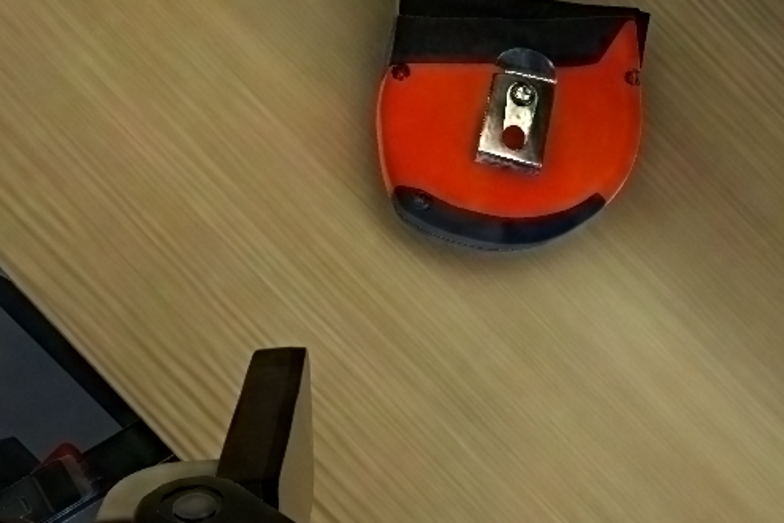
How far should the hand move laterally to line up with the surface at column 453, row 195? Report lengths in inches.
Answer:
Roughly 0.6 inches to the left for the surface at column 453, row 195.
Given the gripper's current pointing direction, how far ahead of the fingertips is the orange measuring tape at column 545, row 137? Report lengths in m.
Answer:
Approx. 0.165 metres.
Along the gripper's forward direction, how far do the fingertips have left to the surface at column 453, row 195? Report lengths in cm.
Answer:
That'd be 16.1 centimetres.
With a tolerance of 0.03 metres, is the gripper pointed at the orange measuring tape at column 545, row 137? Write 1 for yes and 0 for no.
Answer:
1
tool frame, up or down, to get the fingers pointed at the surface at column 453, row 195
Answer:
To aim directly at the surface at column 453, row 195, the end effector must shift, in its own frame, down.
